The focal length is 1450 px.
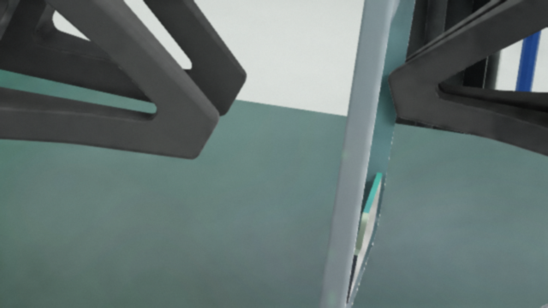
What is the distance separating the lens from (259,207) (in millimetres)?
785

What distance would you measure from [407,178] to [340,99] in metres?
1.35

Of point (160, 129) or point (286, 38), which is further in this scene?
point (286, 38)

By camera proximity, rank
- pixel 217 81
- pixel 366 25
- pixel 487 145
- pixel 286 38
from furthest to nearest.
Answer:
pixel 286 38 > pixel 487 145 > pixel 217 81 > pixel 366 25

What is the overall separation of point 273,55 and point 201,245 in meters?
1.50

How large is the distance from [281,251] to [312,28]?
1.57 meters

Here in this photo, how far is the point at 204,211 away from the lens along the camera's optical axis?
2.563 feet

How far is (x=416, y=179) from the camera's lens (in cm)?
80.8

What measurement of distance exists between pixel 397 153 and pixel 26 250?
0.715ft

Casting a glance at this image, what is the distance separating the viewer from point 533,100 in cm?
45.4

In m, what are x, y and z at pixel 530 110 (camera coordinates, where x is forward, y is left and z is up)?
(0.445, -0.079, 0.013)

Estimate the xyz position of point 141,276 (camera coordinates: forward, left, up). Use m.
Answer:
(0.739, 0.067, -0.063)

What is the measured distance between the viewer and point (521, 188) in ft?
2.64

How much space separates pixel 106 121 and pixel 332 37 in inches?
75.99

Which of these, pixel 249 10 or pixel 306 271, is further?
pixel 249 10

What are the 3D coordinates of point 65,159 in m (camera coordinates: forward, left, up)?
(0.814, 0.117, -0.003)

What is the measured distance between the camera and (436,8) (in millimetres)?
1073

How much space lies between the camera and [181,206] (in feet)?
2.57

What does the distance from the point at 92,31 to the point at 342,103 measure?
179.4 cm

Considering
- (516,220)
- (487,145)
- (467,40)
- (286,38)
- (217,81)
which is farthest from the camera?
(286,38)

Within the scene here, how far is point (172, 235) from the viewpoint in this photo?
2.510 ft

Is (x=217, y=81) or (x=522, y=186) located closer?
(x=217, y=81)

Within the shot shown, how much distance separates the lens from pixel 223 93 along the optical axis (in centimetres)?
40.5
